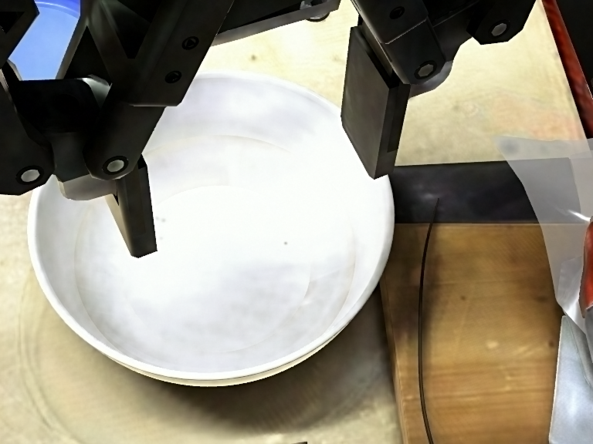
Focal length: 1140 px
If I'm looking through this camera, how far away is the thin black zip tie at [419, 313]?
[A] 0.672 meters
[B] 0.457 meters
B
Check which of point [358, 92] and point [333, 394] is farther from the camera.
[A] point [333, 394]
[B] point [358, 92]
A
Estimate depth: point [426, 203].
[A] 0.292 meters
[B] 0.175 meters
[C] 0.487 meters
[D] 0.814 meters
C
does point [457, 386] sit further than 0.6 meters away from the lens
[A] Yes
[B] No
B
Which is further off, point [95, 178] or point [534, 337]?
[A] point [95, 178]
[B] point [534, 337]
B
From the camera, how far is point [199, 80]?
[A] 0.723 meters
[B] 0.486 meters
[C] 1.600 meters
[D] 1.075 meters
B
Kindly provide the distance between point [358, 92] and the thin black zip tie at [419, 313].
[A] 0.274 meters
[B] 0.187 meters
B
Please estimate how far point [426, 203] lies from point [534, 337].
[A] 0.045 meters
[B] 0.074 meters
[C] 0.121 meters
B
